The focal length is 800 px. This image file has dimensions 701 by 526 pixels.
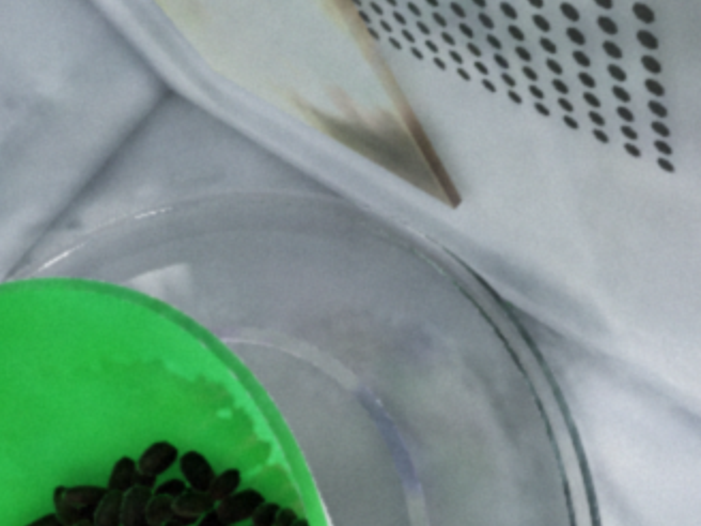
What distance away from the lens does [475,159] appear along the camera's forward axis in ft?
0.561

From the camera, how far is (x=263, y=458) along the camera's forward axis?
0.572 ft

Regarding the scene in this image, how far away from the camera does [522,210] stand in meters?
0.176

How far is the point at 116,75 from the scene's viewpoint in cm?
33.7

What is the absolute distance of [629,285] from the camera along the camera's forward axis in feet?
0.515

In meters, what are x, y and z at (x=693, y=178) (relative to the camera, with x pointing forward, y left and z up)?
(0.107, -0.046, 0.011)

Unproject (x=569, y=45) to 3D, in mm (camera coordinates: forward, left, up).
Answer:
(104, -28, 27)

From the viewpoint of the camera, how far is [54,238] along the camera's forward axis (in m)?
0.341

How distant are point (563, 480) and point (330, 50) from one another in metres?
0.116

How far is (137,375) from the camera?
0.591 ft

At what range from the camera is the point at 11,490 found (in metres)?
0.205

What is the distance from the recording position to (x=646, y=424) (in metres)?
0.203

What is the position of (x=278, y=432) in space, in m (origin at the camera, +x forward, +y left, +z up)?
(0.125, 0.011, -0.027)
